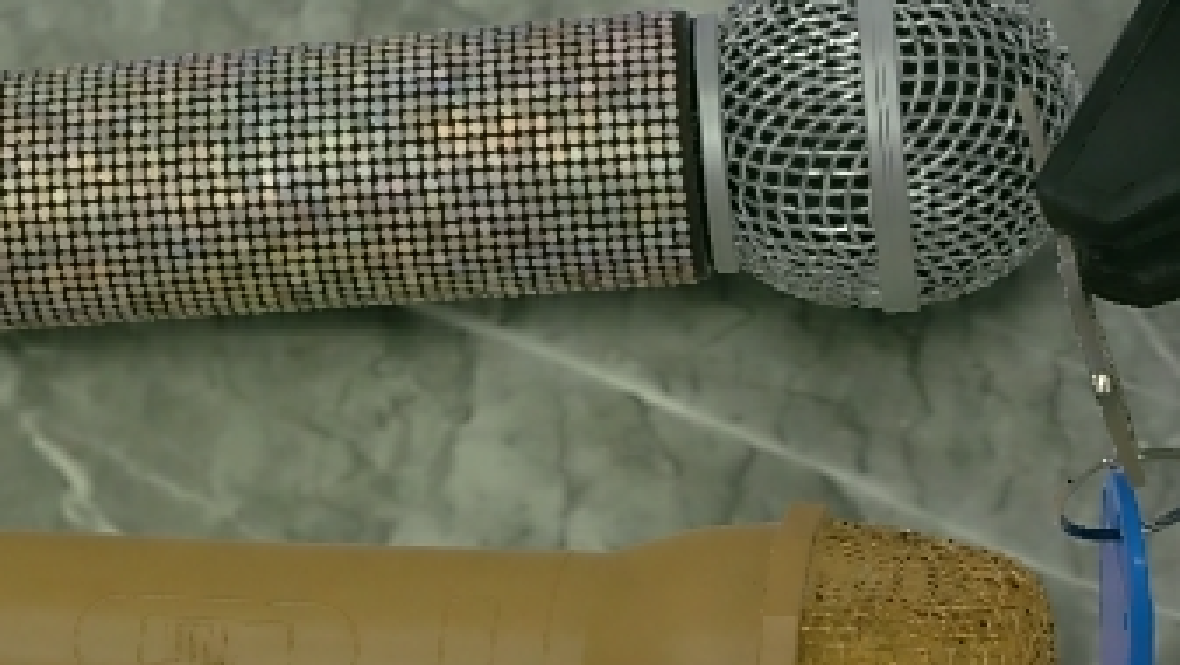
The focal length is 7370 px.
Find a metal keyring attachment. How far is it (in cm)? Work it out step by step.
Position in the image: (1073, 285)
Edges: (1057, 227), (1140, 489)
Size in pixels = √((1140 − 1057)² + (489 − 227)²) = 275 px
Real size ≈ 3.2 cm
Distance = focal length × real size ÷ size in pixels = 7370 × 3.2 ÷ 275 = 85.8 cm
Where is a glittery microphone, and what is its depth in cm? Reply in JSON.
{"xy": [786, 99], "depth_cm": 101.0}
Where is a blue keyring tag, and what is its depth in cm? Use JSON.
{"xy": [1139, 610], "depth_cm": 84.2}
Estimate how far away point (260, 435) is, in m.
1.038
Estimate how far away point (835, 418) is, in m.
1.029
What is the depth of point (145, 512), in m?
1.031
